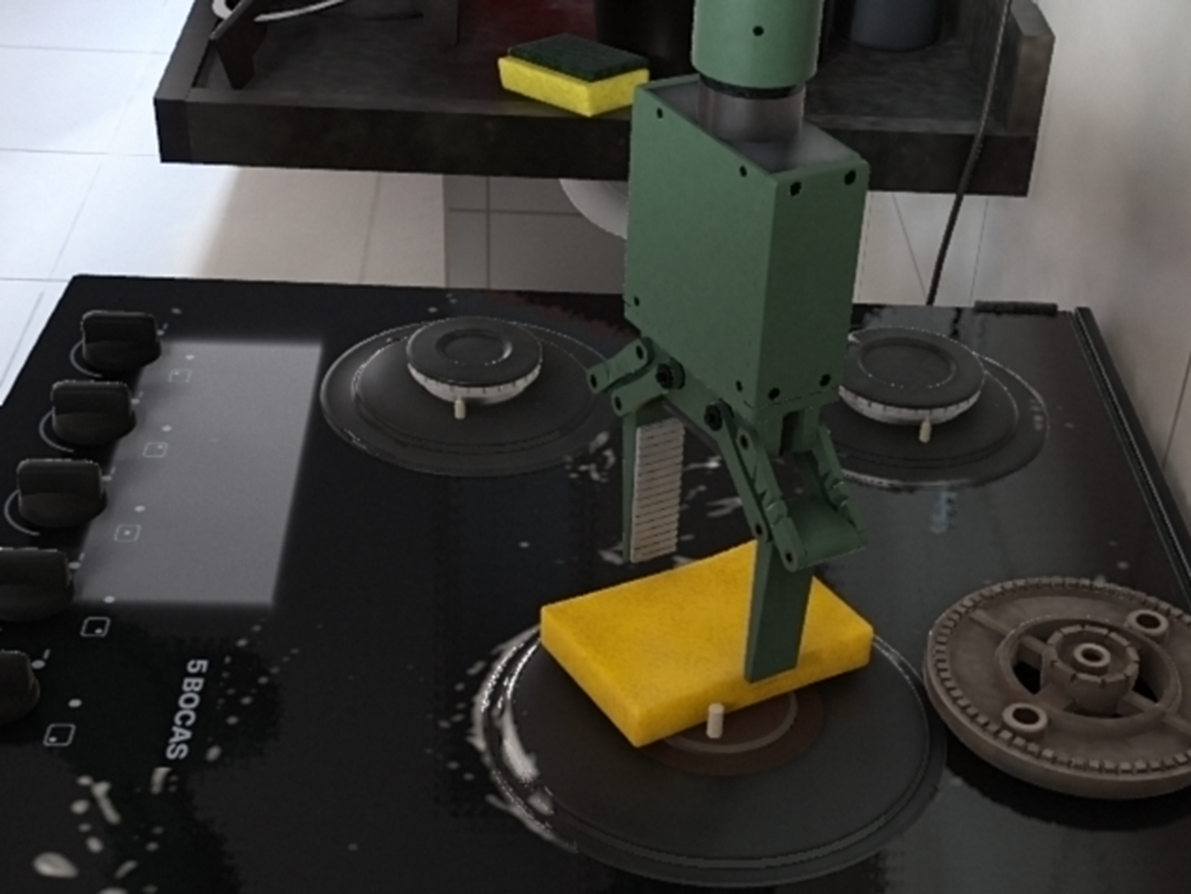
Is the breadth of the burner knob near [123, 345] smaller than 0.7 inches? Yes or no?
no

